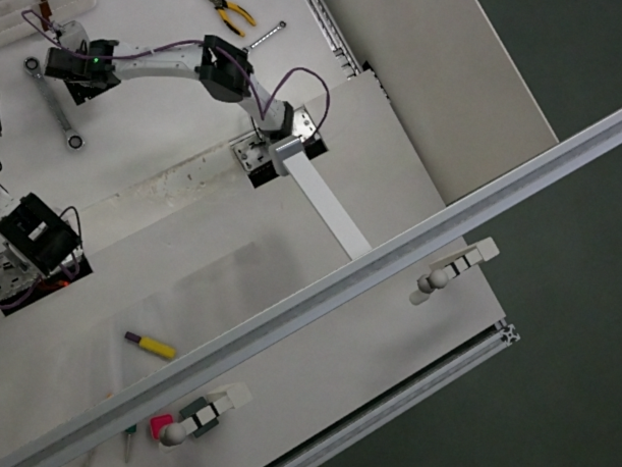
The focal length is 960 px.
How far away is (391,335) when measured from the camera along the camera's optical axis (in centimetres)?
224.9

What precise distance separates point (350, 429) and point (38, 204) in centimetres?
89.4

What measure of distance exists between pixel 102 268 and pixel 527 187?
115.5 centimetres

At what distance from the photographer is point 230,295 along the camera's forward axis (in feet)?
7.133

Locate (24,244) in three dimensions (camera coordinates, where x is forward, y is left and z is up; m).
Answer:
(1.670, 0.496, -0.018)

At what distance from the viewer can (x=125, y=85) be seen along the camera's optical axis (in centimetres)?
220.6

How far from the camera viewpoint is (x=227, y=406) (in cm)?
185.3

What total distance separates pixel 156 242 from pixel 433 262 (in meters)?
0.650

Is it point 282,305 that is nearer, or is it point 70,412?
point 282,305

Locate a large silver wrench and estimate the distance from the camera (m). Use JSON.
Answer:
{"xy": [56, 109], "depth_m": 2.147}

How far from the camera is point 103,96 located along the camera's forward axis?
218.9cm

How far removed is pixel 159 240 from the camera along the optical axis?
7.077 ft

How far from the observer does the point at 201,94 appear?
2.247 m

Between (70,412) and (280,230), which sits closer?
(70,412)

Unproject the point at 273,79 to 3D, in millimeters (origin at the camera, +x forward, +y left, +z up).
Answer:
(2298, 90, 369)

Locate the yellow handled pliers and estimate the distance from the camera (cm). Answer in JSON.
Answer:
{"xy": [218, 7], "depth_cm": 228.2}

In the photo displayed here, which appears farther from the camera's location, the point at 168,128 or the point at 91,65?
the point at 168,128

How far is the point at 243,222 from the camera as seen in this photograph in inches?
87.08

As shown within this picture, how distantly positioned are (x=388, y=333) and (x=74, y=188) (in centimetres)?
78.8
